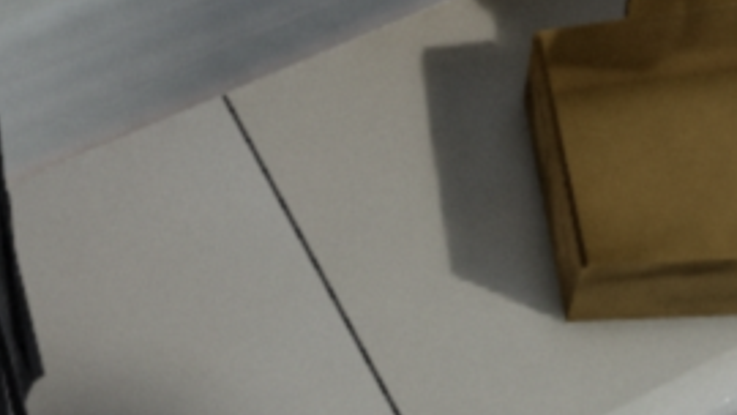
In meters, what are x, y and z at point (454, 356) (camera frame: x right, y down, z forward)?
(0.056, 0.097, 0.829)

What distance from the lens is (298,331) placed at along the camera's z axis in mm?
839

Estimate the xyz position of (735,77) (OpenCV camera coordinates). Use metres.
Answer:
(0.271, -0.095, 0.925)

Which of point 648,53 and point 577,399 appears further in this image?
point 648,53

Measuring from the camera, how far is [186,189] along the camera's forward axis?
2.922ft

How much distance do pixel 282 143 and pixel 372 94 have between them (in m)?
0.077

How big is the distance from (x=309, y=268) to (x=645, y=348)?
228mm

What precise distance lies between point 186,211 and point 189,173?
31 mm

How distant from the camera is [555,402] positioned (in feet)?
2.668

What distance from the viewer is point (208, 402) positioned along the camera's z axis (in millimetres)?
816

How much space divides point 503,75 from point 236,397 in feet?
1.013

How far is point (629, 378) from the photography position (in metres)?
0.820

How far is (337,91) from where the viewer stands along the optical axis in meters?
0.928

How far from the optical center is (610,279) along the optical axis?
782mm

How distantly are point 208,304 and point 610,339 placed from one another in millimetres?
266

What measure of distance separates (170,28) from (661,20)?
0.669 metres

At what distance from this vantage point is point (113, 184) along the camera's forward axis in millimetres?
893

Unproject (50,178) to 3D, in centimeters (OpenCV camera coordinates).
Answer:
(-22.4, -2.0, 89.6)

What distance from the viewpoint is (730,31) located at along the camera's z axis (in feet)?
2.890
